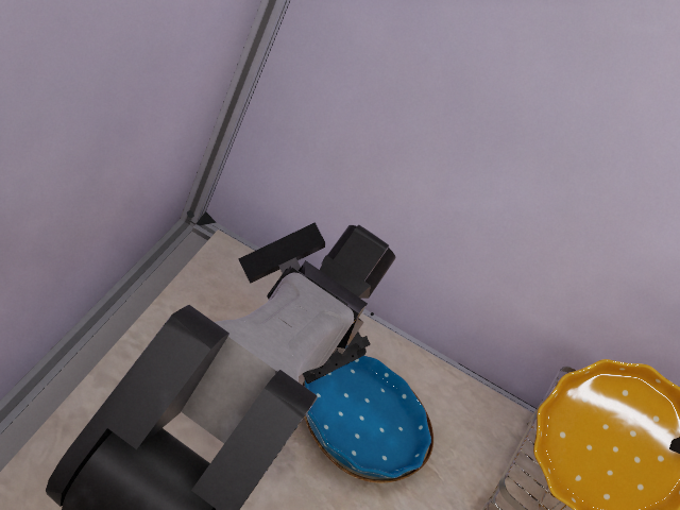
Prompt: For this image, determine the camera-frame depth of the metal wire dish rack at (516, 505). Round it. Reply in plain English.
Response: Measured from the camera, the metal wire dish rack at (516, 505) is 85 centimeters away.

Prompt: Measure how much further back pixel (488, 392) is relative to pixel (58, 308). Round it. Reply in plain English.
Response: How much farther pixel (488, 392) is than pixel (58, 308) from the camera: 27 centimeters.

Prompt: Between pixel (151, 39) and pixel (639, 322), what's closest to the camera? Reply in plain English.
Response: Of pixel (151, 39) and pixel (639, 322), the shallower in depth is pixel (151, 39).

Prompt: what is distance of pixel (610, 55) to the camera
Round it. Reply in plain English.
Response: Pixel (610, 55) sits 89 centimeters from the camera.

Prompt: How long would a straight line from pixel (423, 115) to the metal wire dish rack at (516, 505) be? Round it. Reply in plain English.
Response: Taking depth into account, pixel (423, 115) and the metal wire dish rack at (516, 505) are 54 centimeters apart.

